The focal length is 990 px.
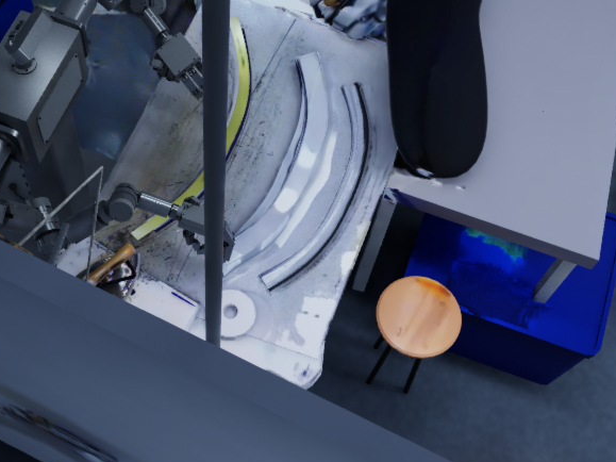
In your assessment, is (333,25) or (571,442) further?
(571,442)

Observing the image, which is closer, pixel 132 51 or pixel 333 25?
pixel 333 25

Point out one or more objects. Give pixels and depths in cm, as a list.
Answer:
- silver iron (111, 278): 285.3 cm
- curved white fabric panel (264, 229): 298.2 cm
- stool (429, 318): 318.9 cm

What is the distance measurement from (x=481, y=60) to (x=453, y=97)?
0.18m

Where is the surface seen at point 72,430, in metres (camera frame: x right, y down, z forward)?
(-0.624, 0.530, 2.627)

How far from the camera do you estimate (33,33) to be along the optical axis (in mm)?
2457

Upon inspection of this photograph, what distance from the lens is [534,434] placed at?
11.944 ft

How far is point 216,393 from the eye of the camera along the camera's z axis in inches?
65.90

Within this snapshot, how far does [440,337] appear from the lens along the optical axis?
10.384 feet

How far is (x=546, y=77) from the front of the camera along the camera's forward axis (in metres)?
3.25

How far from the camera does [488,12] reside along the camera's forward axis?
3348mm

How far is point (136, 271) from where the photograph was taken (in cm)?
291.3

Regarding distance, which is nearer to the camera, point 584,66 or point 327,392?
point 584,66

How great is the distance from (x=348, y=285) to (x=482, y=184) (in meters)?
0.94

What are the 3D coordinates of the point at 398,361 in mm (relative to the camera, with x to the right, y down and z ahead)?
(340, 490, 3716)

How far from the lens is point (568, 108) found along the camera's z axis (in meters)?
3.21

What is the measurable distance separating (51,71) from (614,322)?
7.837ft

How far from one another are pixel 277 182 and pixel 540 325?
1040 mm
